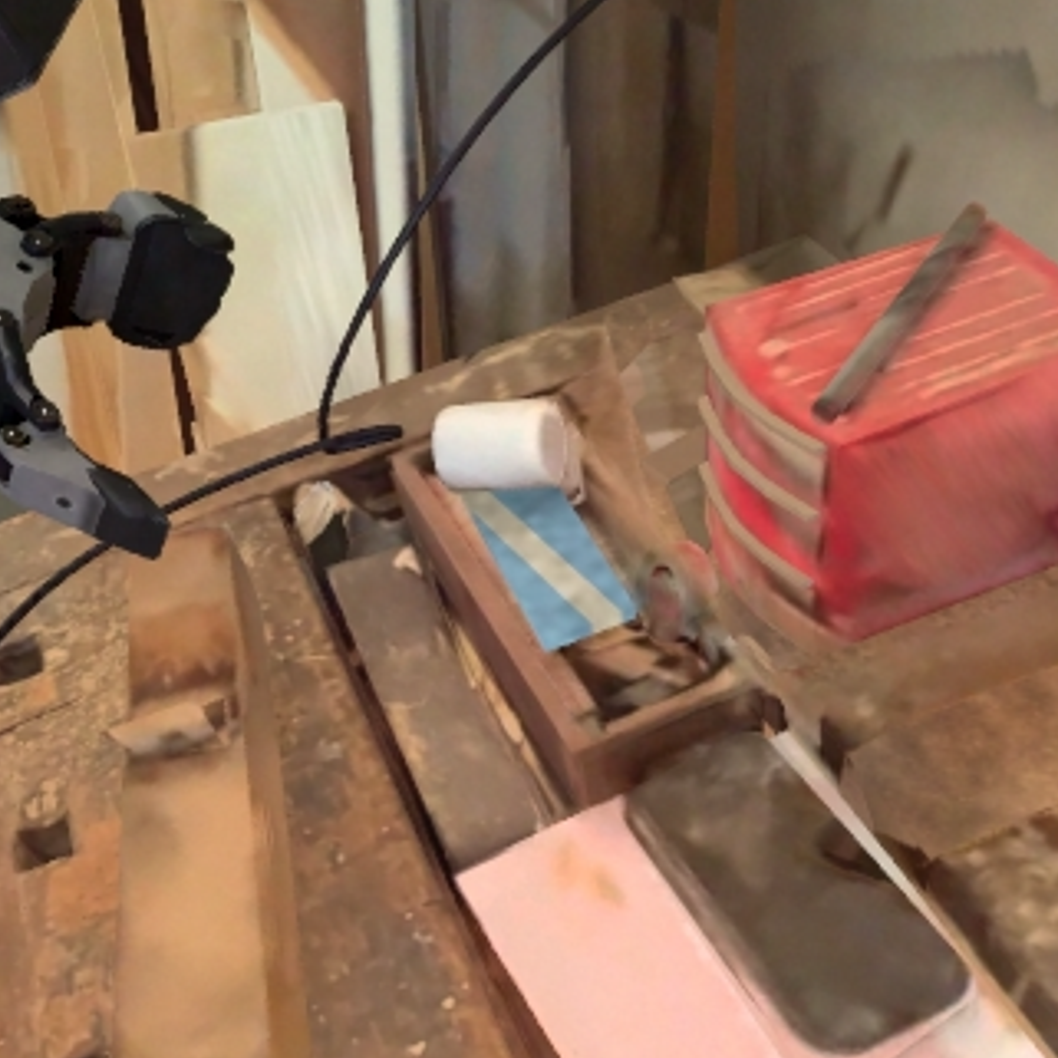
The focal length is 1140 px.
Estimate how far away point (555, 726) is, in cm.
58.4
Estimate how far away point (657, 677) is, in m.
0.628
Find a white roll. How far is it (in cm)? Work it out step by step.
Position in the image: (492, 440)
Opposite edges: (432, 451), (566, 440)
Size in pixels = √((566 - 432)² + (451 - 440)²) = 134 px
Real size ≈ 8.3 cm
Distance from the camera = focal length × real size / size in pixels = 1140 × 8.3 / 134 = 70.6 cm
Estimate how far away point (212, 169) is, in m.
0.804
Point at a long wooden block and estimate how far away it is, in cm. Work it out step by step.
Position in the image: (219, 944)
Opposite edges: (119, 883), (289, 864)
Size in pixels = √((289 - 119)² + (883 - 864)²) = 171 px
Real size ≈ 7.8 cm
Distance from the camera = focal length × real size / size in pixels = 1140 × 7.8 / 171 = 52.0 cm
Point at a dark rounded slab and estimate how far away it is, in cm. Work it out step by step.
Position in the image: (746, 861)
Opposite edges: (690, 758), (908, 1057)
Size in pixels = √((908 - 690)² + (1057 - 758)²) = 370 px
Real size ≈ 17.4 cm
Distance from the camera = focal length × real size / size in pixels = 1140 × 17.4 / 370 = 53.6 cm
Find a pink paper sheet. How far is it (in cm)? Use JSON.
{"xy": [558, 914], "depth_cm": 53.8}
